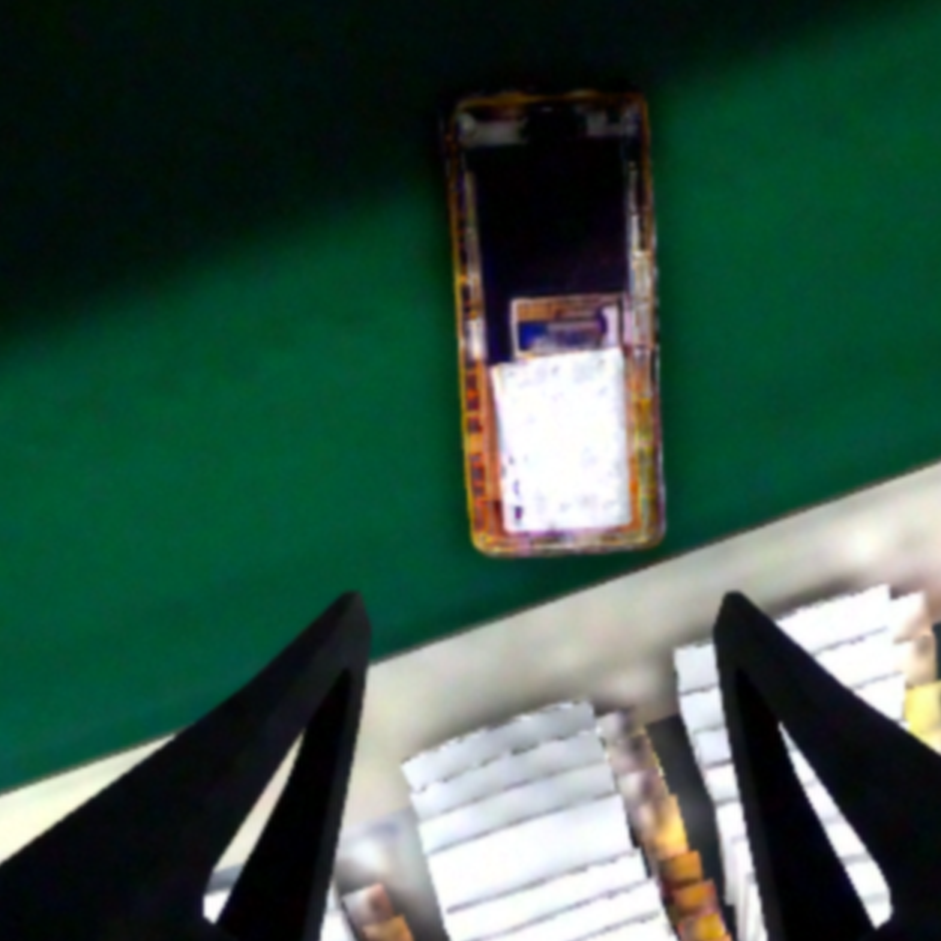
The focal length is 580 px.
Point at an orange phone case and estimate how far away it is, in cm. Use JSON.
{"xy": [507, 175], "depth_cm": 15.4}
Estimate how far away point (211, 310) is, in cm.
16.6
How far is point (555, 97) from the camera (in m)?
0.153
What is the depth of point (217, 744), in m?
0.074
